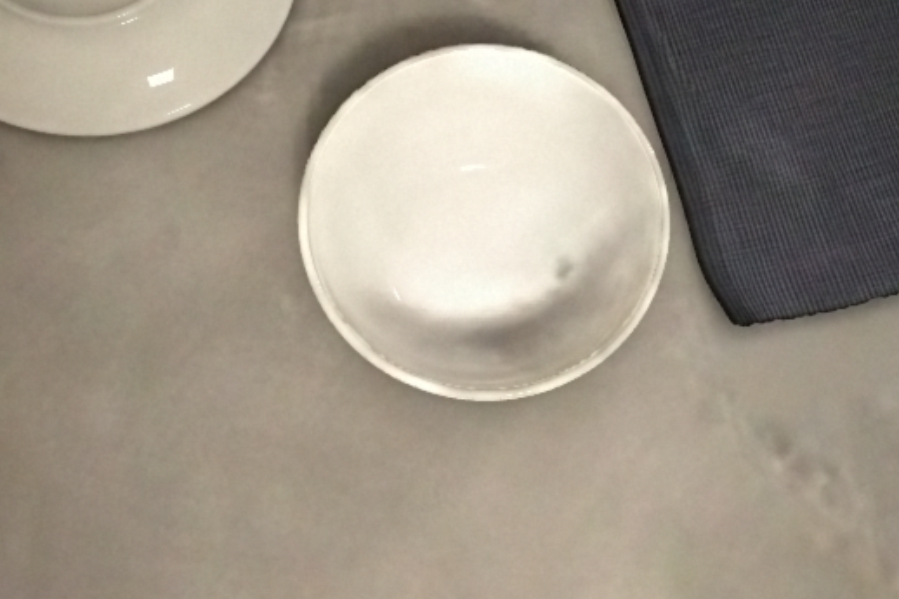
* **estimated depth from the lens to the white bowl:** 451 millimetres
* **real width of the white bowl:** 153 millimetres
